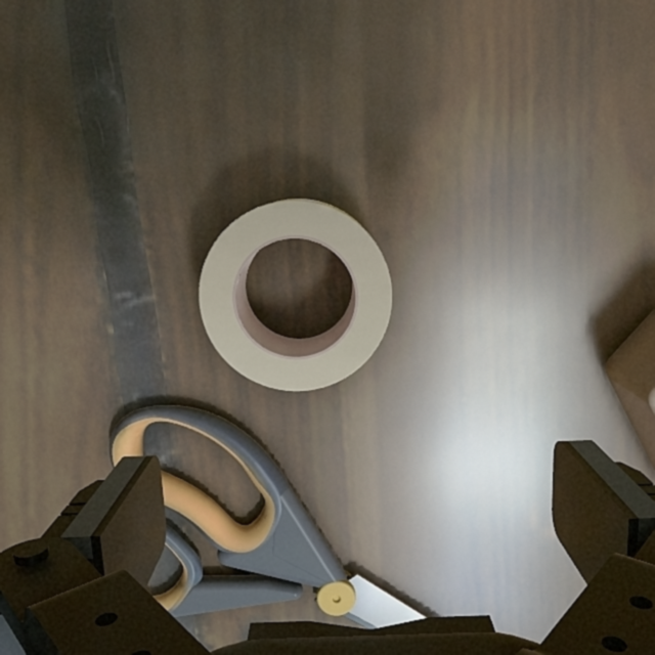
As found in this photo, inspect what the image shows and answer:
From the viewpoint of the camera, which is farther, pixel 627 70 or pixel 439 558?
pixel 439 558

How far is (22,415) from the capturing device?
0.26 m

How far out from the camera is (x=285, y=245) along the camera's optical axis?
243mm

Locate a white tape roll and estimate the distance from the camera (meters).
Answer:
(310, 358), 0.224 meters

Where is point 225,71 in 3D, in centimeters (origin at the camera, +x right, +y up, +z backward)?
(-3.5, 8.8, -23.1)

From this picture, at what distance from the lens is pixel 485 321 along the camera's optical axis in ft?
0.82

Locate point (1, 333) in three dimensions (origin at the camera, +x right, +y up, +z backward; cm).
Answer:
(-12.1, -0.2, -25.0)

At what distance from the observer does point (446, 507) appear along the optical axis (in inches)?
10.40

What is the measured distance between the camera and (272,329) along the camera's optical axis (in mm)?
250

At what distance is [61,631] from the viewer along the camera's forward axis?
0.08 metres

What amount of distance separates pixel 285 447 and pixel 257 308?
0.06 metres

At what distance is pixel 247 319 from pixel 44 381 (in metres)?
0.09

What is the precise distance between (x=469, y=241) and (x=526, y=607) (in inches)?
5.93

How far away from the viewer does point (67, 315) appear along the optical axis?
249mm

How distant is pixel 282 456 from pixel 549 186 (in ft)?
0.46

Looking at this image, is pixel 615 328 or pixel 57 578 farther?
pixel 615 328

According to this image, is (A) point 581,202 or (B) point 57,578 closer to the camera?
(B) point 57,578

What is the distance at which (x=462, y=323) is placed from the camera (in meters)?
0.25
